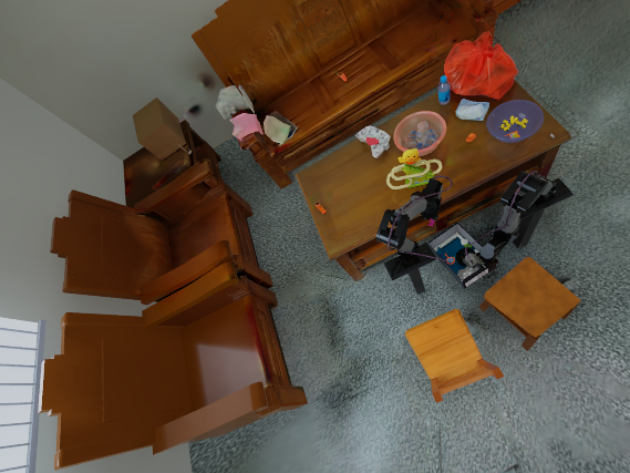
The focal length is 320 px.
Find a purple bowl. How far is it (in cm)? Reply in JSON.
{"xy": [533, 119], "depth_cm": 152.0}
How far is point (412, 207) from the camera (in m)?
1.21
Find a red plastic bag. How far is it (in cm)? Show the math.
Pixel: (463, 75)
Endpoints: (456, 43), (501, 98)
Apparent size = √((501 − 456)² + (98 − 43)²) = 71 px
Physical size ≈ 36.4 cm
Depth = focal length × physical size / apparent size = 320 × 36.4 / 71 = 164.1 cm
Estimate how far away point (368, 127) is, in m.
1.83
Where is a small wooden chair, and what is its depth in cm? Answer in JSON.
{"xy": [447, 349], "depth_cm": 154.4}
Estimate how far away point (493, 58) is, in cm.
152.3
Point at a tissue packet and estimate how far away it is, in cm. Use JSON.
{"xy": [468, 111], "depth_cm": 165.2}
